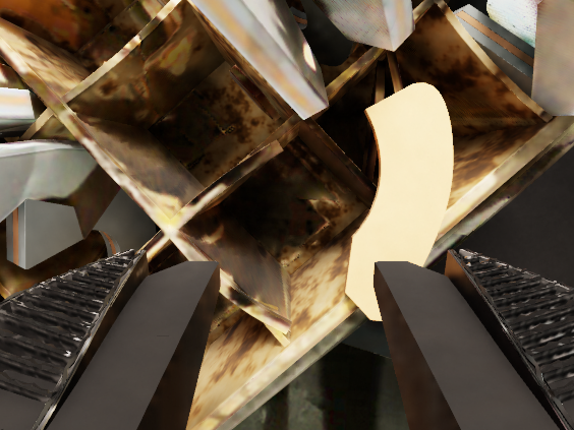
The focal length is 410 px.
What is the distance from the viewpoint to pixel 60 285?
9.0 centimetres

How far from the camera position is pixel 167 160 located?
10.02 inches

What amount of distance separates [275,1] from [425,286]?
0.119m

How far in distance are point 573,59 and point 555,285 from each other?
0.304 feet

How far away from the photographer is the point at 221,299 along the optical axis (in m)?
0.290

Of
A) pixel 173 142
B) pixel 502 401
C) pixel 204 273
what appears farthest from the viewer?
pixel 173 142

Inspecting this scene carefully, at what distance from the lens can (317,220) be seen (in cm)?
28.2

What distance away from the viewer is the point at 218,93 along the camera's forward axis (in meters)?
0.272

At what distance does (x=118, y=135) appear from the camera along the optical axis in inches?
8.27

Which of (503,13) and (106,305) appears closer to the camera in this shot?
(106,305)

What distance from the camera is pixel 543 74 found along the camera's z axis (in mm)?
152

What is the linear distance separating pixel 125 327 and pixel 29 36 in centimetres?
21.0

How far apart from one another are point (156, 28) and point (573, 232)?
15.61 inches

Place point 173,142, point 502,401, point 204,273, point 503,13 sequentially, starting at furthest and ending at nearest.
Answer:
1. point 173,142
2. point 503,13
3. point 204,273
4. point 502,401

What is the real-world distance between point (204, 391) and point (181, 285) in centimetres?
13.8

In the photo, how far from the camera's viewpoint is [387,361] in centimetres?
67.6

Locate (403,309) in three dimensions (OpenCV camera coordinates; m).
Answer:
(0.024, 0.019, 0.087)

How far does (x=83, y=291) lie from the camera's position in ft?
0.289

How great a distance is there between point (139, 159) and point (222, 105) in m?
0.084

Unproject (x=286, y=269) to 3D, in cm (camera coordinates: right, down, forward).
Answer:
(-0.1, 3.7, 28.7)

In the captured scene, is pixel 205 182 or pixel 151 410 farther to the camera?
pixel 205 182

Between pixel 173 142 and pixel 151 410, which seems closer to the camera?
pixel 151 410

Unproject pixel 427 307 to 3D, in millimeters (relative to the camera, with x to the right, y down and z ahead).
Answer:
(30, 19, 88)
